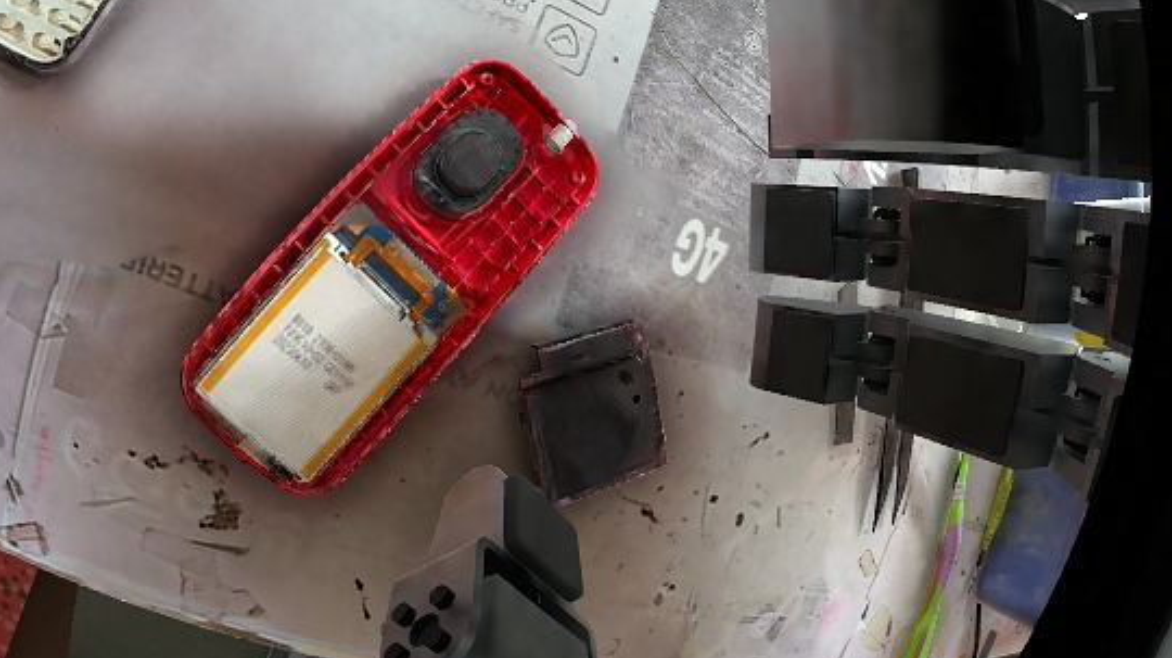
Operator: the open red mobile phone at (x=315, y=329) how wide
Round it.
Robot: Best guess: 5 centimeters.
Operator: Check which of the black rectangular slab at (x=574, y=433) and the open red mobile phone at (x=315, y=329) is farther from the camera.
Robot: The black rectangular slab is the more distant one.
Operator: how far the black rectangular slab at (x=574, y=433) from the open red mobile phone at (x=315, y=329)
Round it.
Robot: The distance is about 7 centimeters.
